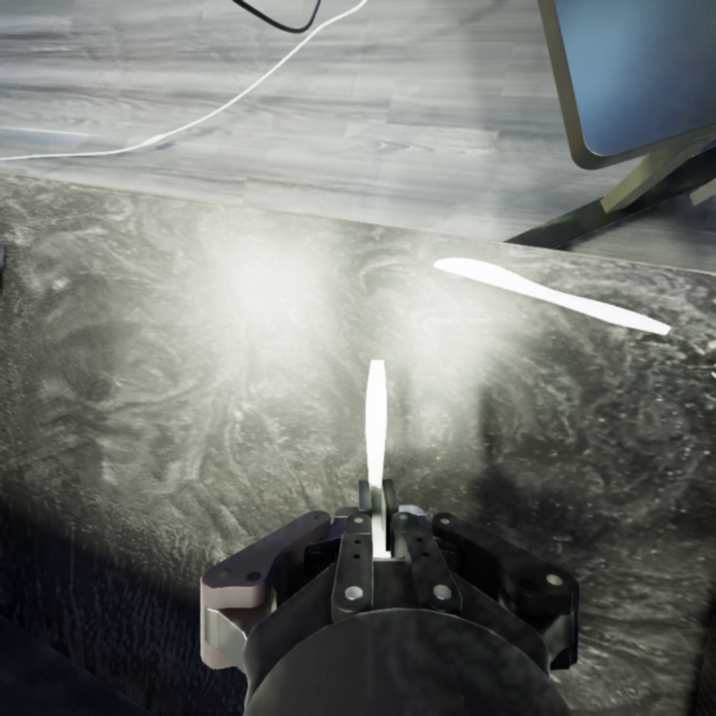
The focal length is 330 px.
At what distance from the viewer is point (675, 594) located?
0.25 m

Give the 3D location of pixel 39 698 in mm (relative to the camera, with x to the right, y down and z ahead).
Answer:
(-365, 391, 384)

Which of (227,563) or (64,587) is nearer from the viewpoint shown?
(227,563)

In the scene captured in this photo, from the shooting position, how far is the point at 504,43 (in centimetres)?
103.4

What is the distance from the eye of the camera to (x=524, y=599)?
10.8 centimetres

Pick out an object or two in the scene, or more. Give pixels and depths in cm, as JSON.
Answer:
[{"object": "white plastic knife", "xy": [537, 290], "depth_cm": 26.6}]

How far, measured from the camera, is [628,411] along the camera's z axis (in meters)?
0.26

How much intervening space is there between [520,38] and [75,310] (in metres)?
1.39

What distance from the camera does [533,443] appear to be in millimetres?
273

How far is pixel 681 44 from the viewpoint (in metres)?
0.28

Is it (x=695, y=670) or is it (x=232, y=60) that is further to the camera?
(x=232, y=60)

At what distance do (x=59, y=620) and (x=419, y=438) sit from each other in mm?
533

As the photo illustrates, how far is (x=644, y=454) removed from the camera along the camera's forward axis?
25.3 cm

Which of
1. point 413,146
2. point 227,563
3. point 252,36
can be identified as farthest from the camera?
point 252,36

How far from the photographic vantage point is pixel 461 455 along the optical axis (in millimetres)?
289

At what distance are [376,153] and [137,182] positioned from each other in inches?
41.27

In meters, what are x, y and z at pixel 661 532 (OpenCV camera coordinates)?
(0.228, 0.132, 0.252)

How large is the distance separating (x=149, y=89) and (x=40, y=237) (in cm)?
146.3
